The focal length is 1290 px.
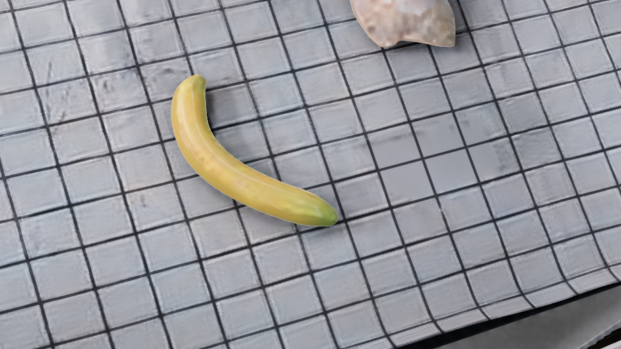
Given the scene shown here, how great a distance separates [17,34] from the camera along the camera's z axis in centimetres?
116.8

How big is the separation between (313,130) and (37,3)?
27.6 centimetres

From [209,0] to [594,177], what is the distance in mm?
412

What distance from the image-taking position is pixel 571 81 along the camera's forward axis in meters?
1.296

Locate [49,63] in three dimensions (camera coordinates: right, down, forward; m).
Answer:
(-0.233, -0.100, 1.167)

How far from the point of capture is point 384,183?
121.0cm

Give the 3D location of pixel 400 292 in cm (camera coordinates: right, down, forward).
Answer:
(8.2, 10.8, 117.7)

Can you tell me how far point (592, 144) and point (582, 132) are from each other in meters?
0.015

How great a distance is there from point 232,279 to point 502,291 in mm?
256

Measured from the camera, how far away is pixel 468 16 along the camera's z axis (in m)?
1.290

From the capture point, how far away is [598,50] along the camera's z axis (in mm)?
1316

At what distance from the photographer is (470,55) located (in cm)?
127.7

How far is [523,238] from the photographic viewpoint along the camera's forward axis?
1225 mm

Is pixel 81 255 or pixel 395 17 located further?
pixel 395 17

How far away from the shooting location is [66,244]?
111.7 centimetres

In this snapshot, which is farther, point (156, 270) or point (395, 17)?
point (395, 17)
